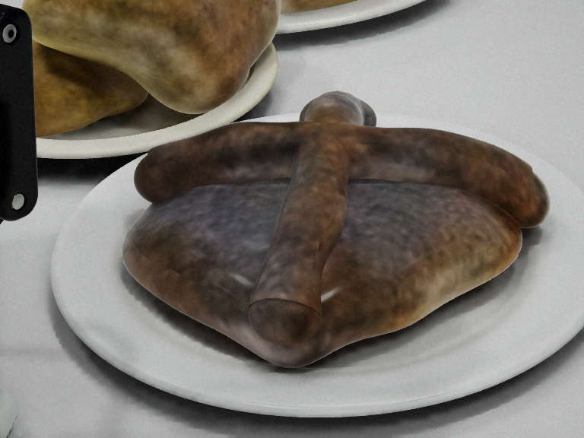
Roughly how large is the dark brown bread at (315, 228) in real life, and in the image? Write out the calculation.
True span ≈ 13.6 cm
Endpoints: (140, 284), (526, 162)
Span in the image = √((526 − 140)² + (284 − 162)²) = 405 px
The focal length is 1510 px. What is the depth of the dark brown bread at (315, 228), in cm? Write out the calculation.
Depth = focal length × true span / span in the image = 1510 × 13.6 / 405 = 50.7 cm
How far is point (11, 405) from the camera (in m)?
0.448
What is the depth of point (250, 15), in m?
0.608
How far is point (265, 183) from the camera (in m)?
0.508
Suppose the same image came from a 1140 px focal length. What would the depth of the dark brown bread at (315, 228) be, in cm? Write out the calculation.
Depth = focal length × true span / span in the image = 1140 × 13.6 / 405 = 38.3 cm
